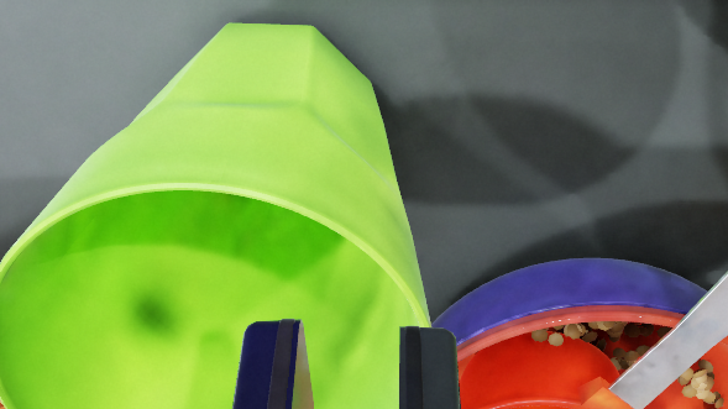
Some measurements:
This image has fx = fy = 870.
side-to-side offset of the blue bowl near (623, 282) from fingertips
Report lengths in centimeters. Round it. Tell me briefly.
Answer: I'd say 7 centimetres right.
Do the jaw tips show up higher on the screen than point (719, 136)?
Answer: No.
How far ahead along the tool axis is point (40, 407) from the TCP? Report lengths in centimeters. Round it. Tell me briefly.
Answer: Close to 4 centimetres.
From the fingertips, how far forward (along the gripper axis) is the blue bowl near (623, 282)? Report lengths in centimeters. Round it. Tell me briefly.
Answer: About 11 centimetres.
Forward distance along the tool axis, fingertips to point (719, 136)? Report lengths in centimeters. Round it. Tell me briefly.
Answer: Point (719, 136) is 14 centimetres ahead.
